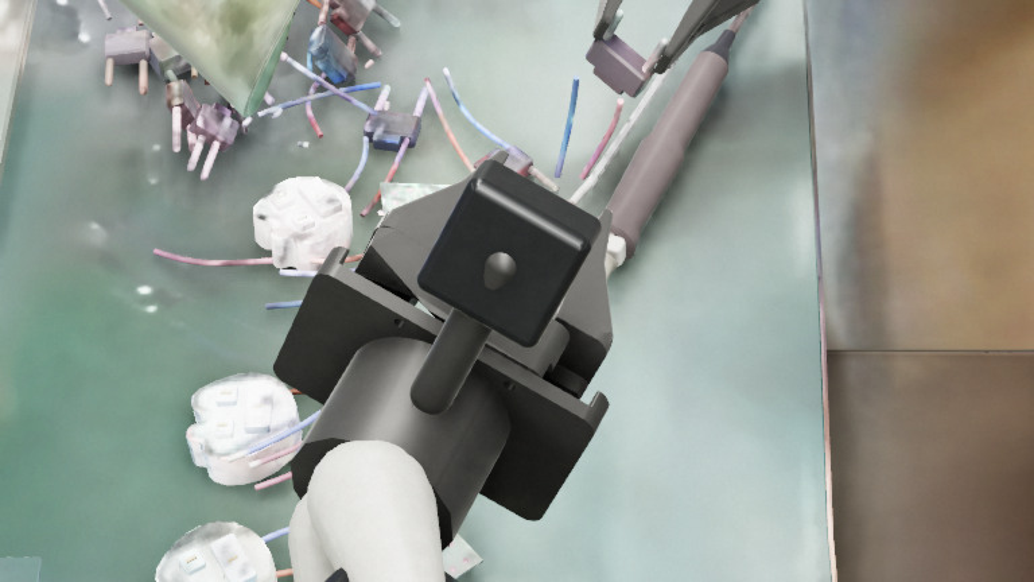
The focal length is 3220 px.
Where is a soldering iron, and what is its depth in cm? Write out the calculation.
Pixel: (665, 140)
Endpoints: (642, 140), (683, 161)
Apparent span = sqrt((683 - 642)^2 + (161 - 140)^2) = 46 px
Real span ≈ 1.9 cm
Distance from the camera = focal length * real span / apparent span = 3220 * 1.9 / 46 = 133.0 cm
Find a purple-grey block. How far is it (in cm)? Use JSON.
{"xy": [622, 65], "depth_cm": 113.3}
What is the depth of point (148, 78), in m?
1.36
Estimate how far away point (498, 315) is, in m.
0.97
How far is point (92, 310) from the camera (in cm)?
128.0
